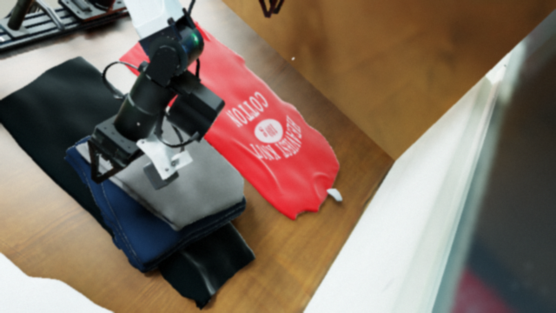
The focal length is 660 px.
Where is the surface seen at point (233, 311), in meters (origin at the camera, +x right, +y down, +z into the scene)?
(-0.077, 0.268, 1.138)

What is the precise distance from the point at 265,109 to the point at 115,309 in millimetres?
778

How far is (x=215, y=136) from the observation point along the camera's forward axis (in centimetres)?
144.1

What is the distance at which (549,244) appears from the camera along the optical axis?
640 millimetres

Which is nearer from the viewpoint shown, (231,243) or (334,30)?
(231,243)

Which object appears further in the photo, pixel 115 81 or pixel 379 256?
pixel 115 81

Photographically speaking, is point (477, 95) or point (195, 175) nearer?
point (195, 175)

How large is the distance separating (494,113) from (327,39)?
0.60 meters

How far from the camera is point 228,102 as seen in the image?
1576mm

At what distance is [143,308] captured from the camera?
102.9 cm

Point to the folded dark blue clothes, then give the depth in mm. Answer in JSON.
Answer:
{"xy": [147, 233], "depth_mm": 1075}

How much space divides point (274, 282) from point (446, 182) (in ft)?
1.24

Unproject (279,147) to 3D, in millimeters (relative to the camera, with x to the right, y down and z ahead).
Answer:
(3, -22, 1571)

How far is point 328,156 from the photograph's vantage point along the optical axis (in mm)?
1680

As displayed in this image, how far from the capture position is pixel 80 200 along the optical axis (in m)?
1.09

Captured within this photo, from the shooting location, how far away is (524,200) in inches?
31.79

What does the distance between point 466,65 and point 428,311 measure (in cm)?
111.1

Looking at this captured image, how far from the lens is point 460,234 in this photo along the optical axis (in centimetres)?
92.7
